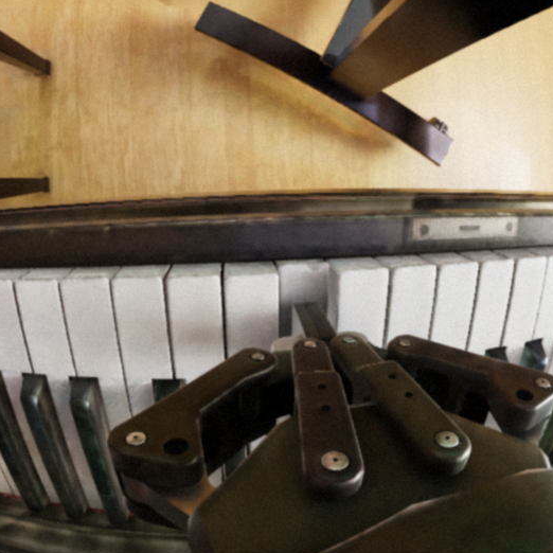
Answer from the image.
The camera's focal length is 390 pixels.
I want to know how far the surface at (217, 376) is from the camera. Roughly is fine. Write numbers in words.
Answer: eleven centimetres
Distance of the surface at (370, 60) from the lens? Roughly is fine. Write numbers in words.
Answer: fifty-four centimetres
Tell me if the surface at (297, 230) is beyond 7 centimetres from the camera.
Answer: yes
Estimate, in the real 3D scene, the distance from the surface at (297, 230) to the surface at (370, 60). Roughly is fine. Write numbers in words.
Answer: fifty centimetres
